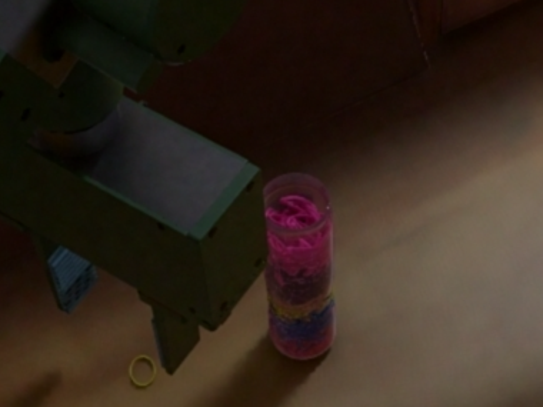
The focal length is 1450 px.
Q: What's the distance from my viewpoint to the surface at (83, 146) (inches)?
A: 22.9
Q: What's the distance from my viewpoint to the plastic bottle @ (286, 277) (inches)?
A: 27.6
Q: What's the distance from my viewpoint to the surface at (106, 187) (inches)?
A: 22.7
